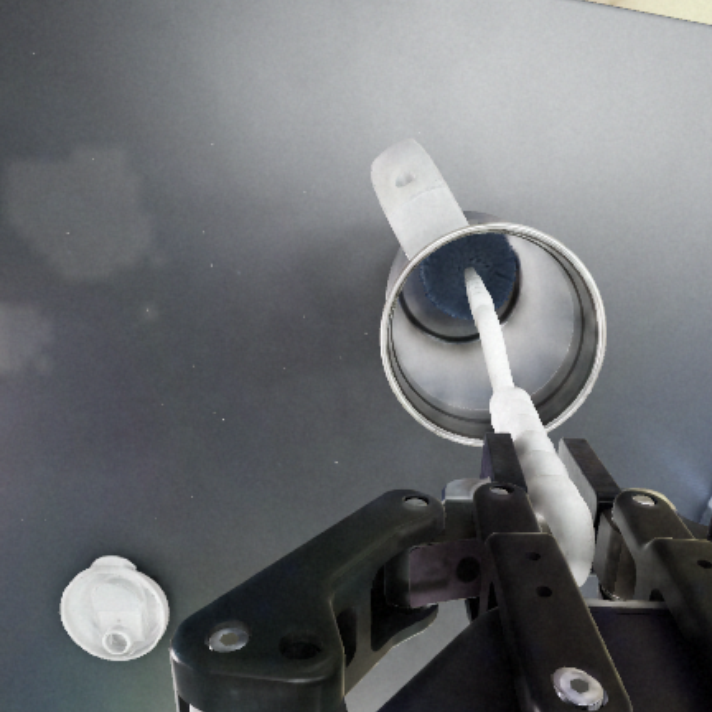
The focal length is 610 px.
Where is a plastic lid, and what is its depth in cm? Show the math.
Location: (132, 607)
Opposite edges: (78, 575), (151, 648)
Size in pixels = √((151 - 78)² + (648 - 575)²) = 103 px
Actual size ≈ 8.7 cm
Distance from the camera = focal length × actual size / size in pixels = 610 × 8.7 / 103 = 51.5 cm
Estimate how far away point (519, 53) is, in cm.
39.6
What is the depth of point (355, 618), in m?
0.105
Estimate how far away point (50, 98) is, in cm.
40.3
